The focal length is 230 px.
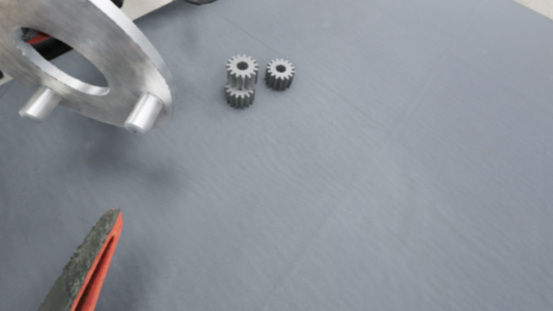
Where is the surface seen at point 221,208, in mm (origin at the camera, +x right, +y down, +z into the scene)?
(-65, 63, 262)

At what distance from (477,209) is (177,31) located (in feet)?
1.69

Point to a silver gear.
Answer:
(278, 69)

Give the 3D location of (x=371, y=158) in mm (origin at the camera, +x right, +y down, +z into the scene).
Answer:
(131, 5, 325)

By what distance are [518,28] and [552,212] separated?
0.43m

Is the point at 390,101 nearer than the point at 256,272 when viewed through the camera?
No

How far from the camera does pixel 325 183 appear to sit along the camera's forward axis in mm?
297

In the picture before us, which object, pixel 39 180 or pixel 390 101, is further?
pixel 390 101

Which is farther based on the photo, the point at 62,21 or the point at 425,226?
the point at 425,226

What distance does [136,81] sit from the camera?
0.14m

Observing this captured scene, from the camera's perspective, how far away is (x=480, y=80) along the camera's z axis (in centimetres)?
43.3

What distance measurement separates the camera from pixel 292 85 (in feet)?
1.19

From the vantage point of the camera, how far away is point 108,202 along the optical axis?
0.804ft

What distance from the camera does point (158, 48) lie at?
13.99 inches

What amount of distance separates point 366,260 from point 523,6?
727mm

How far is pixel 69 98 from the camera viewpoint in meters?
0.17

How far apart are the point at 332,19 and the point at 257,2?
14.8 centimetres

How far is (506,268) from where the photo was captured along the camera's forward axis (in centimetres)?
28.6
